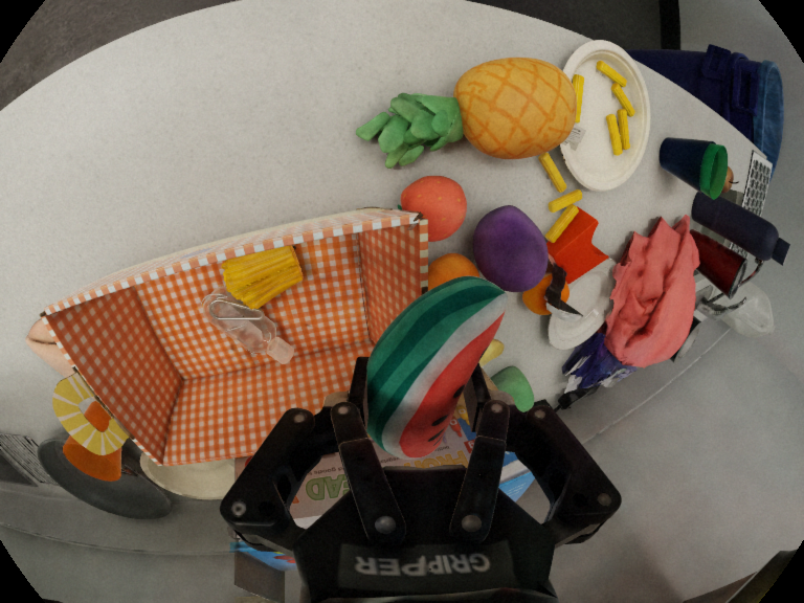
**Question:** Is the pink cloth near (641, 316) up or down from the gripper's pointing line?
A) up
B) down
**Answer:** B) down

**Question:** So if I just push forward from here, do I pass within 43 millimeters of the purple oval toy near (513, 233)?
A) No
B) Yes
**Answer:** A) No

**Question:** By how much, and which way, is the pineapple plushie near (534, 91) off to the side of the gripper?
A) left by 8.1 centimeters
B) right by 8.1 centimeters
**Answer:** B) right by 8.1 centimeters

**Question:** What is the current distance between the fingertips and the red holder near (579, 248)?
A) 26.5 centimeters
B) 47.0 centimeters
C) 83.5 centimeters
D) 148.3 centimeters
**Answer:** A) 26.5 centimeters

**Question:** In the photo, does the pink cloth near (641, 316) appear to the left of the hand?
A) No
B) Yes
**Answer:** A) No

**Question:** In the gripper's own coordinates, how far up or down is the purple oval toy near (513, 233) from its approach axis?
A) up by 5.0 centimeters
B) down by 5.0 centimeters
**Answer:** A) up by 5.0 centimeters

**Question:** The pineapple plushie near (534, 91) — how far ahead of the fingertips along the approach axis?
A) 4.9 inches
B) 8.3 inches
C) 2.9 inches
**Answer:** C) 2.9 inches

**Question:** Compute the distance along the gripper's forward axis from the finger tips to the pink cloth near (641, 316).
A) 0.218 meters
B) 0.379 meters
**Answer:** A) 0.218 meters

